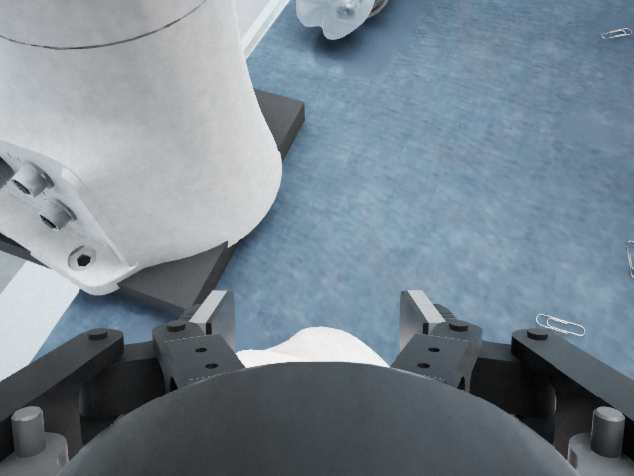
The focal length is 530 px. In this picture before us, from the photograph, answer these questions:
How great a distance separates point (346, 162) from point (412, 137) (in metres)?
0.054

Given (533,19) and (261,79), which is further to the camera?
(533,19)

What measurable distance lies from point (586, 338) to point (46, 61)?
302mm

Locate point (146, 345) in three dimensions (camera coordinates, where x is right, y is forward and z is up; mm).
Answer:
(-45, 142, -29)

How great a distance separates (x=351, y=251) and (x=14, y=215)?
0.204 metres

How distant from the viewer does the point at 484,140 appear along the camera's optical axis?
381mm

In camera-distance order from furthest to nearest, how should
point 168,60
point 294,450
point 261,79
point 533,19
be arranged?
1. point 533,19
2. point 261,79
3. point 168,60
4. point 294,450

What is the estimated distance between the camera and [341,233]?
0.340 m

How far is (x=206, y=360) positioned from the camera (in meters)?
0.107

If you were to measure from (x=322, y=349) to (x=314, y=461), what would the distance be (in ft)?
0.693

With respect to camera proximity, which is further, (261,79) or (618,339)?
(261,79)

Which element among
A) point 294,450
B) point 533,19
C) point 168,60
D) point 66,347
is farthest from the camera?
point 533,19

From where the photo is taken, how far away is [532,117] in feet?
1.290

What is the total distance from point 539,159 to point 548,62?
0.106 metres

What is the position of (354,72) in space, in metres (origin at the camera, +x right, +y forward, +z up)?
(0.029, 0.420, 0.131)

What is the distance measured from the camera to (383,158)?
0.373m

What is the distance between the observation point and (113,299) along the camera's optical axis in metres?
0.315

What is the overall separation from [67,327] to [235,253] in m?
0.105

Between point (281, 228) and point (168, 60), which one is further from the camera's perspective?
point (281, 228)

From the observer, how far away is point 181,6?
0.676ft

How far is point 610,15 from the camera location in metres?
0.457

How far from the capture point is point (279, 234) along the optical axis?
0.339 metres

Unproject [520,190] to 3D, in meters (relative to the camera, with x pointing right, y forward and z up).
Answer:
(0.137, 0.358, 0.032)
